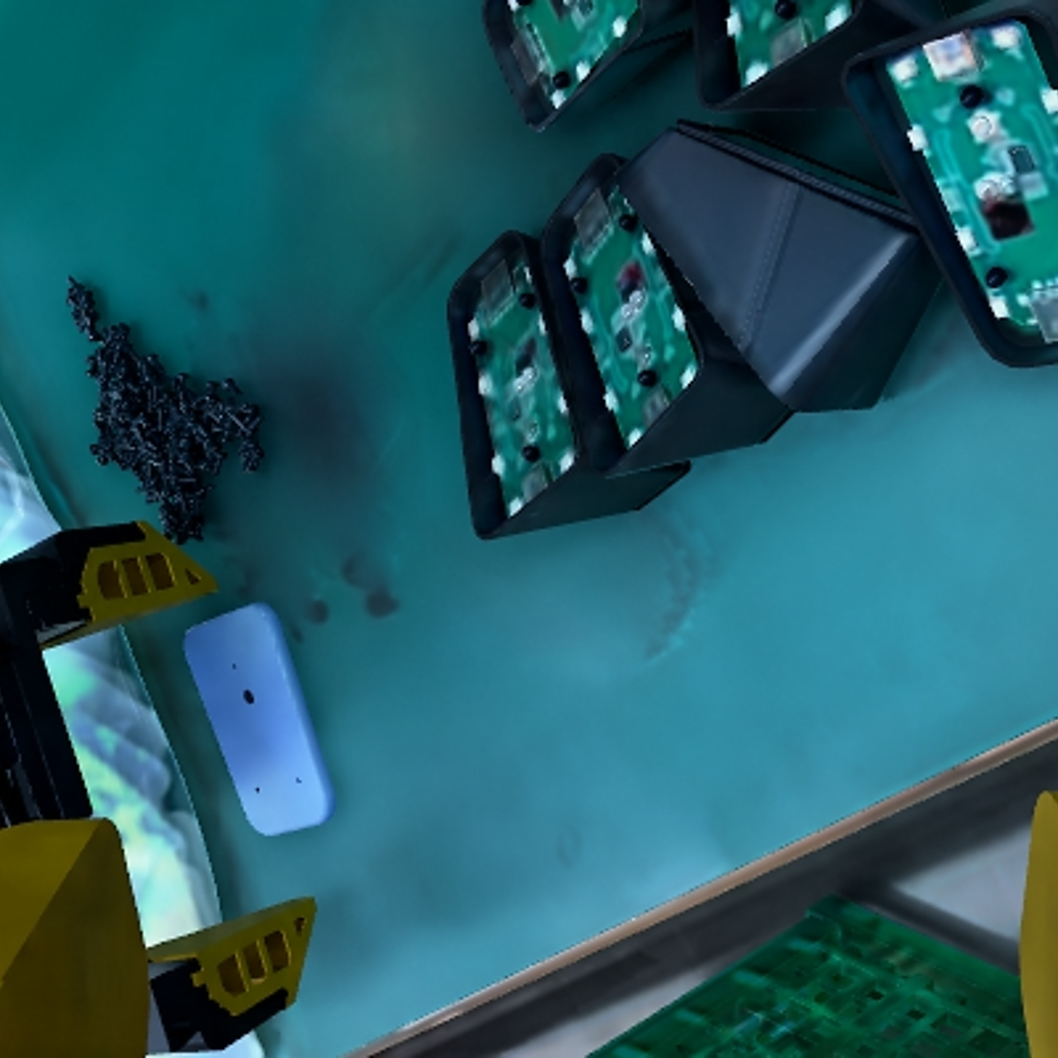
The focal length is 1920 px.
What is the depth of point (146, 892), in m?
0.623
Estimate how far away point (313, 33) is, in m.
0.512
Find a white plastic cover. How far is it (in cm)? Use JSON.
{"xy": [247, 670], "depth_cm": 59.4}
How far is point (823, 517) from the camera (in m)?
0.430
